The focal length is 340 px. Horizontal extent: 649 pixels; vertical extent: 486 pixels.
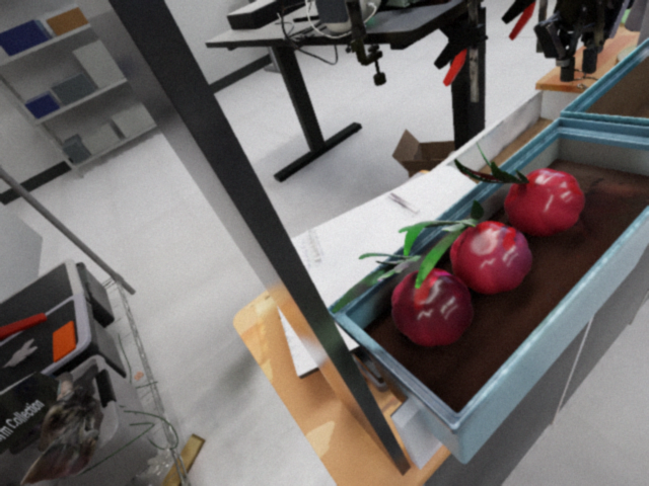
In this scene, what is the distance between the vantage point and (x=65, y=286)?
115.5 cm

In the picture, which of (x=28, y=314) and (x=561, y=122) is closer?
(x=561, y=122)

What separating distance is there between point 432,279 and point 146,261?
181.2cm

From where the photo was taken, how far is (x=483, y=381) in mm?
186

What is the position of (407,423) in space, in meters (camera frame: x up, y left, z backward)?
(-0.117, -0.053, -0.220)

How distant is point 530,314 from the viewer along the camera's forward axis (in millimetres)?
205

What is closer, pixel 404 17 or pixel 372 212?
pixel 372 212

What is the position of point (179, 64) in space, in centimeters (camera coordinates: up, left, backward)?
(4.1, 3.3, -7.8)

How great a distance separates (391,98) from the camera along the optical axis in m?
2.225

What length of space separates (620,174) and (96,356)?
110.4 centimetres

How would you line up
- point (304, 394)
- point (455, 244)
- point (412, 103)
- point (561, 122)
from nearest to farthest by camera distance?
1. point (455, 244)
2. point (561, 122)
3. point (304, 394)
4. point (412, 103)

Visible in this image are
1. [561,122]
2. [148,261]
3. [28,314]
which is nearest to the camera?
[561,122]

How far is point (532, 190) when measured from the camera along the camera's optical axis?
234 millimetres

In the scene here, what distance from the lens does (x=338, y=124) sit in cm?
220.1

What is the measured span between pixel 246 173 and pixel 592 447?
3.092 feet

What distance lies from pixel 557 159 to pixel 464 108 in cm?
74.7

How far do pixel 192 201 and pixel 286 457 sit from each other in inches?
62.49

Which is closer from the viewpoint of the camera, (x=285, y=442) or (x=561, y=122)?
(x=561, y=122)

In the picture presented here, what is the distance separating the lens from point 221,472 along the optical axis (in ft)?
2.919

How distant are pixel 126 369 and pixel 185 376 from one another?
0.280 meters

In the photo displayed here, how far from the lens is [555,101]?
0.663 metres

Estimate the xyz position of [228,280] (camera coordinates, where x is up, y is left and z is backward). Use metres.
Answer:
(-0.159, 0.402, -1.427)

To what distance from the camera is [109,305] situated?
4.290 ft
